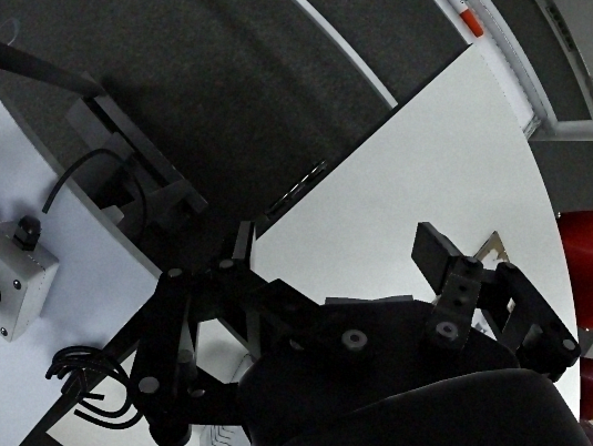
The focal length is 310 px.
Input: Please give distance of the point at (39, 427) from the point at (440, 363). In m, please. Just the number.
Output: 1.903
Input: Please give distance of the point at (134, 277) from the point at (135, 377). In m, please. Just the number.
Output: 0.203
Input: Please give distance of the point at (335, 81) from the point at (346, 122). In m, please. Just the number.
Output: 0.148
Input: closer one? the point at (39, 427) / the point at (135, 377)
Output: point at (135, 377)
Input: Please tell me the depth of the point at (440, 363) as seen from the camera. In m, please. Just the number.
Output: 0.070
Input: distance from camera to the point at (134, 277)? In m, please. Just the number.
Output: 0.239
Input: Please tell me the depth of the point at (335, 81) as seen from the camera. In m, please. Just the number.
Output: 0.981
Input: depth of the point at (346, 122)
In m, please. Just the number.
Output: 1.013
